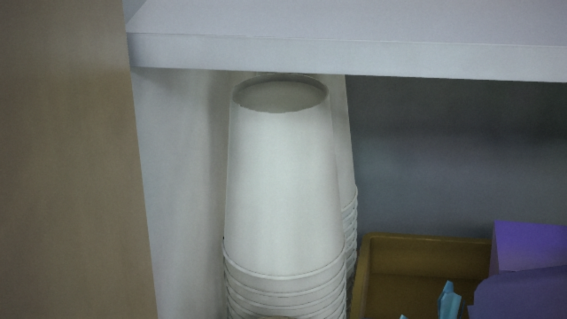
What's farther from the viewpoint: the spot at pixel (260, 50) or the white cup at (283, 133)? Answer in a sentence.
The white cup at (283, 133) is further.
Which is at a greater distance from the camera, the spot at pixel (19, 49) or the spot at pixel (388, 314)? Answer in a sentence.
The farther one is the spot at pixel (388, 314).
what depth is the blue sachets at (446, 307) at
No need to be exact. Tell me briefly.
Somewhere near 0.56 m.
